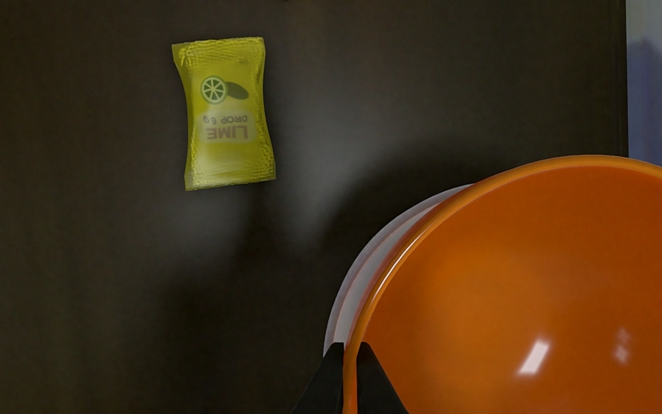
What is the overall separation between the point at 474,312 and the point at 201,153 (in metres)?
0.12

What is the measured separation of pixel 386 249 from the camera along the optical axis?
0.17m

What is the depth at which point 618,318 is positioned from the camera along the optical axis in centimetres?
13.5

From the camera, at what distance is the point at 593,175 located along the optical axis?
4.08 inches

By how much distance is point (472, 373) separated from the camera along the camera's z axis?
0.15 m

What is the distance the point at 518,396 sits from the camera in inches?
5.69

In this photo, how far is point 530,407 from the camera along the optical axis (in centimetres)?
14.3

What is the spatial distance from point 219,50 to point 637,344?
18.9 centimetres

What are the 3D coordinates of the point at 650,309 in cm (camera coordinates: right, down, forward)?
(10.4, 3.3, 12.8)

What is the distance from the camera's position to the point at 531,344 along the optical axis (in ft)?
0.48

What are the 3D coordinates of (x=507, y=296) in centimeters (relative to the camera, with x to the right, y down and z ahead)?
(6.5, 3.3, 14.5)

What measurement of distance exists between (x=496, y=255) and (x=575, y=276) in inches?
1.11

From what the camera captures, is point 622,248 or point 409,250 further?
point 622,248

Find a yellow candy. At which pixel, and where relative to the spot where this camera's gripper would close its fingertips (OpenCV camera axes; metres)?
[227,100], offset (-0.047, -0.084, 0.055)

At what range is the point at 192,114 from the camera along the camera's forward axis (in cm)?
16.0

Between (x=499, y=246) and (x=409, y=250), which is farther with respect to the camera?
(x=499, y=246)

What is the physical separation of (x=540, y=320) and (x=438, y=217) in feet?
0.29

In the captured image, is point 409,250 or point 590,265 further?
point 590,265
